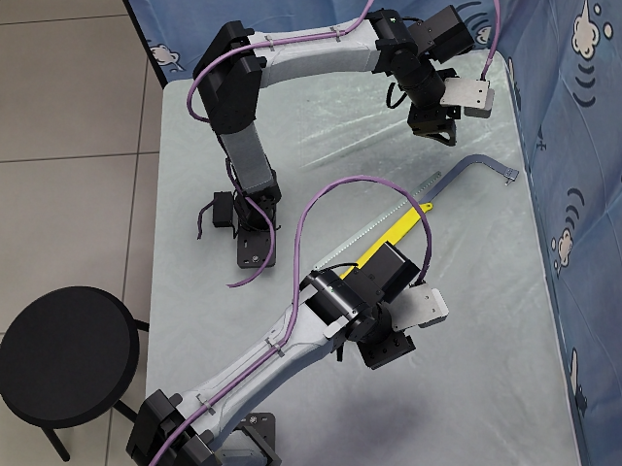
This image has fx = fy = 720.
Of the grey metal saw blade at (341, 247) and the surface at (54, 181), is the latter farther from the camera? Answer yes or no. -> Yes
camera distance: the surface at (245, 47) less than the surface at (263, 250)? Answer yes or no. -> Yes
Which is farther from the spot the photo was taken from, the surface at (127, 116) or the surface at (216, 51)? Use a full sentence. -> Between the surface at (127, 116) and the surface at (216, 51), the greater distance from the camera belongs to the surface at (127, 116).
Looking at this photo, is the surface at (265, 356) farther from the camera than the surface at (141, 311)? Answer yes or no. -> No
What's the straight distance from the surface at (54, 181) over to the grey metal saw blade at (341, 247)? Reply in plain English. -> Straight-line distance, the surface at (54, 181) to the grey metal saw blade at (341, 247): 1.36 m.
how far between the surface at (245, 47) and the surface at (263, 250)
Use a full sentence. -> The real-world distance between the surface at (245, 47) and the surface at (263, 250) is approximately 0.46 m.
